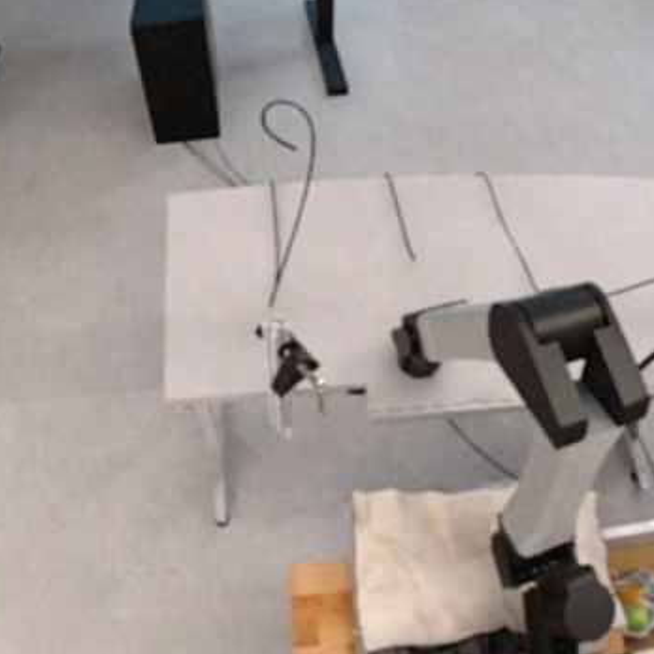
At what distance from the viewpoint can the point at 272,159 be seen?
1.882 m

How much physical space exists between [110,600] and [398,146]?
4.831ft

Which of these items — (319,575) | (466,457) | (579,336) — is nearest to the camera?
(579,336)

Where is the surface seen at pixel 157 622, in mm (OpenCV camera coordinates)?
(-324, 572, 1154)

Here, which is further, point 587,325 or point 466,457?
point 466,457

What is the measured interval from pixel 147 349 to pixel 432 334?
3.132ft

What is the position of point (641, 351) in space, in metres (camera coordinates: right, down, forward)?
(0.460, 0.024, 0.890)

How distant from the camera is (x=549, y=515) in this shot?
0.551 meters

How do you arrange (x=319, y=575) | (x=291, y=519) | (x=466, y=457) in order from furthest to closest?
(x=466, y=457) → (x=291, y=519) → (x=319, y=575)

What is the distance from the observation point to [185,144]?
1.911 m

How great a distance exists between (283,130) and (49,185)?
723 millimetres

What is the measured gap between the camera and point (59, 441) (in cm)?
136.3

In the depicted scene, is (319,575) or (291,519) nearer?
(319,575)

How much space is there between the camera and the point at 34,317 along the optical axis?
155.1 centimetres

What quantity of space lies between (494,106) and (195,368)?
5.371ft

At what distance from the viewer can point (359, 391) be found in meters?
0.851

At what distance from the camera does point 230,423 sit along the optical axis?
140.5 cm

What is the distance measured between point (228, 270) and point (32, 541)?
2.516 ft

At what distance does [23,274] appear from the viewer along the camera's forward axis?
1631mm

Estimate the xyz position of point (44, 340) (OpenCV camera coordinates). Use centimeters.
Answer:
(-69.2, 2.2, 151.4)

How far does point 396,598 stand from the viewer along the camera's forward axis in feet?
2.210

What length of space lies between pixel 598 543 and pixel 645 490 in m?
0.736
